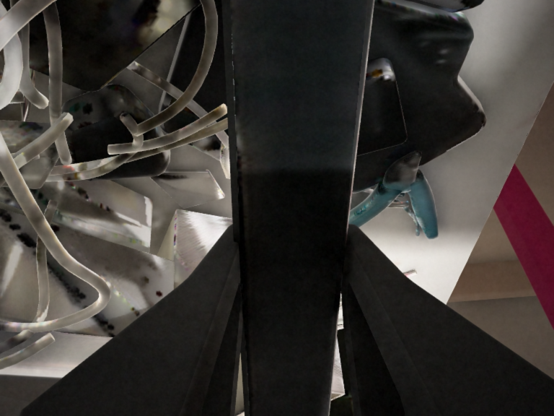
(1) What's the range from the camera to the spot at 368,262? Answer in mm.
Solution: 107 millimeters.
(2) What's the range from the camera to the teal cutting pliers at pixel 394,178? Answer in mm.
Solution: 256 millimeters.
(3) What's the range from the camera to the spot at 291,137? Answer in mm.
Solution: 102 millimeters.
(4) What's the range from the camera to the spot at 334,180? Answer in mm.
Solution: 108 millimeters.
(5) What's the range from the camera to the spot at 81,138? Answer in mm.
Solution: 223 millimeters.
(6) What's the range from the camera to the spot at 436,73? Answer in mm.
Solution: 212 millimeters.
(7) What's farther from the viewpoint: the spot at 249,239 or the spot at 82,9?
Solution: The spot at 82,9.
